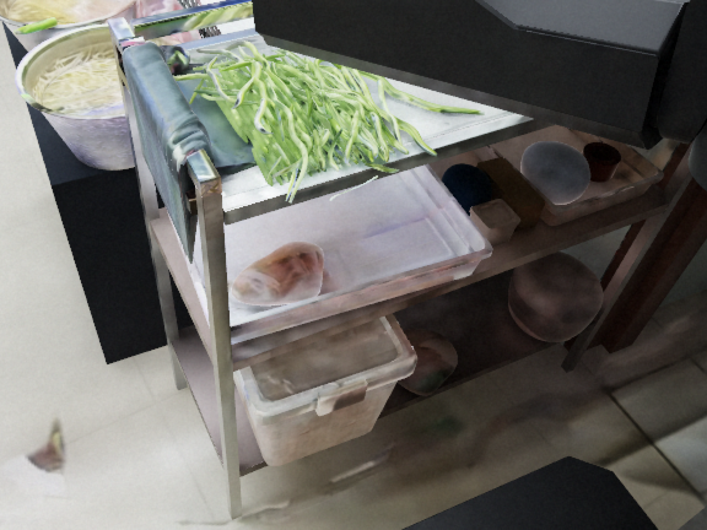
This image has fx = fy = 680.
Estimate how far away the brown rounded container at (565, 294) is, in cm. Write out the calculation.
Physical size: about 20.5 cm
Edges: (511, 315), (599, 282)
Size in pixels = sqrt((599 - 511)^2 + (315 - 282)^2) = 94 px
Depth = focal length * physical size / size in pixels = 680 * 20.5 / 94 = 148.3 cm
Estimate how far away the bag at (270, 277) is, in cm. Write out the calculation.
Physical size: about 16.6 cm
Edges: (232, 289), (323, 263)
Size in pixels = sqrt((323 - 232)^2 + (289 - 263)^2) = 95 px
Depth = focal length * physical size / size in pixels = 680 * 16.6 / 95 = 118.8 cm
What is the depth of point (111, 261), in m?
1.535
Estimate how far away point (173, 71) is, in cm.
100.7
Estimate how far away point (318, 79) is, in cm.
95.2
